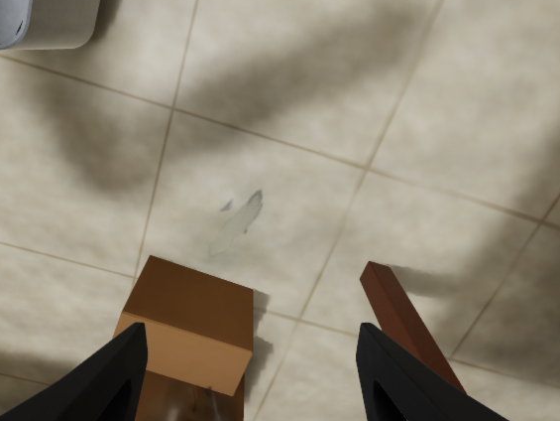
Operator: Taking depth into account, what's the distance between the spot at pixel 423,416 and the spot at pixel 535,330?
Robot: 109.3cm
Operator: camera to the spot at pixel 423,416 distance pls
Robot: 7.4cm
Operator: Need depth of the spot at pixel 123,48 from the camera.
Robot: 61.5cm
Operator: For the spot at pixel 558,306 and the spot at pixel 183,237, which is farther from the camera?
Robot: the spot at pixel 558,306
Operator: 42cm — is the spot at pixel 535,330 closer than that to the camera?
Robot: no
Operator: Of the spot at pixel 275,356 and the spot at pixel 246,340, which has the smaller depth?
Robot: the spot at pixel 246,340
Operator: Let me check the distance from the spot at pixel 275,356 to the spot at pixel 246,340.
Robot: 27.8cm
